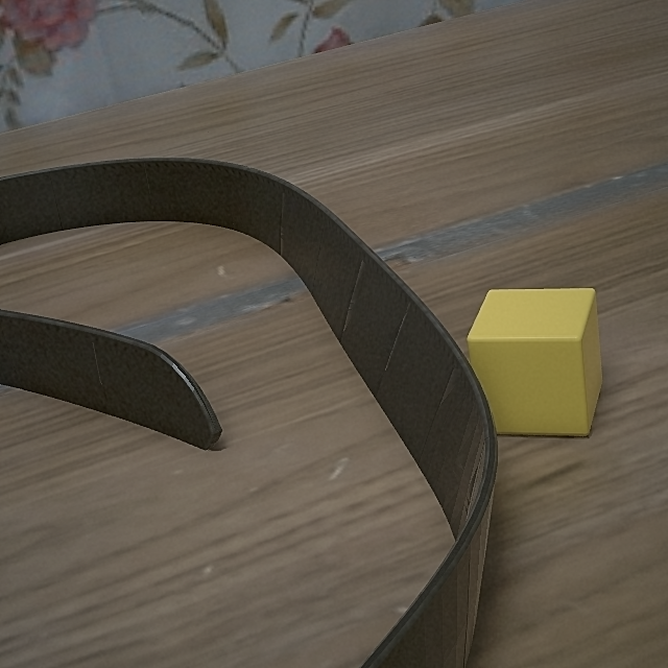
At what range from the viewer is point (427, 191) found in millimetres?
453

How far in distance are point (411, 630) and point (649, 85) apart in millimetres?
370

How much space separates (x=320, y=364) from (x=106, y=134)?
0.273m

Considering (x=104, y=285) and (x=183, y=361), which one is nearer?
(x=183, y=361)

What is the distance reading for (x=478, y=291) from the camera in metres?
0.373

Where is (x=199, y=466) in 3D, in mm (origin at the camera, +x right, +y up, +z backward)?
(-32, -31, -310)

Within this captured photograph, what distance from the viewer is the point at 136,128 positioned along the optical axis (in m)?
0.583

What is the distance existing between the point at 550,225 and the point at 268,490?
0.509 ft

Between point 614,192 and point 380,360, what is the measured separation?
0.446 ft

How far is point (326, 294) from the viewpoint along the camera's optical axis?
374 millimetres

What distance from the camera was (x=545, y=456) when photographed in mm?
290

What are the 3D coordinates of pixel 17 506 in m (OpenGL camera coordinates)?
(-0.074, -0.040, -0.306)

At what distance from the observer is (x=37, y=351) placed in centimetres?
34.9

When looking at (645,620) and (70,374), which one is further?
(70,374)

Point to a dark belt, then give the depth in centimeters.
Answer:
[460,424], 27.4 centimeters

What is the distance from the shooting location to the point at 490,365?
29.2 cm

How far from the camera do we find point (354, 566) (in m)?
0.265

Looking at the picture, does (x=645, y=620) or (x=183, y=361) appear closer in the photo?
(x=645, y=620)
